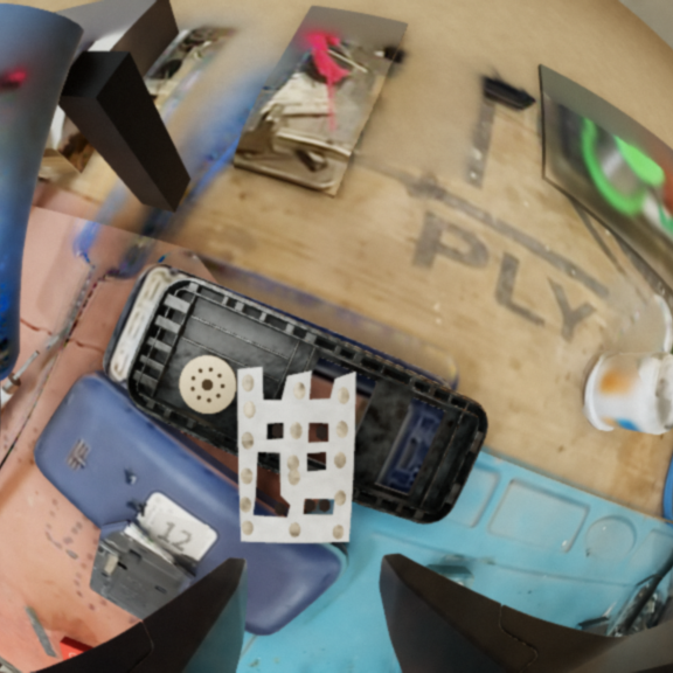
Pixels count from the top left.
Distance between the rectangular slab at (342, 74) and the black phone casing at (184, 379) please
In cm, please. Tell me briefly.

Close to 13.7 cm.

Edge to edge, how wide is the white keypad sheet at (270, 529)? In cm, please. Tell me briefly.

It measures about 3.3 cm.

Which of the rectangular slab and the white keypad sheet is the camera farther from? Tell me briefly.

That would be the rectangular slab.

